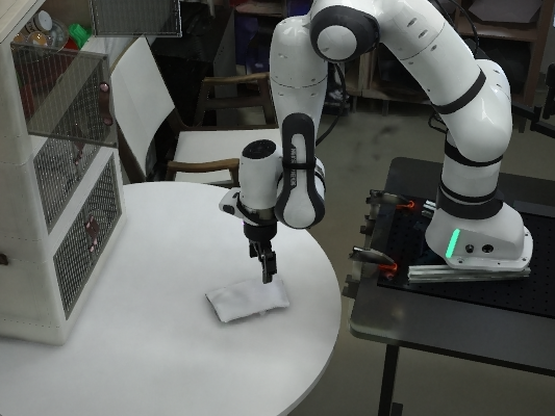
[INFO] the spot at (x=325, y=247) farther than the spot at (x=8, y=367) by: 1.41 m
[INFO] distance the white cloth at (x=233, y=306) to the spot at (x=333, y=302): 0.25 m
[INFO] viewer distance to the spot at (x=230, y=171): 2.87 m
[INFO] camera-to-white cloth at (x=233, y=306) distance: 2.21 m
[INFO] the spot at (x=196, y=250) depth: 2.38 m
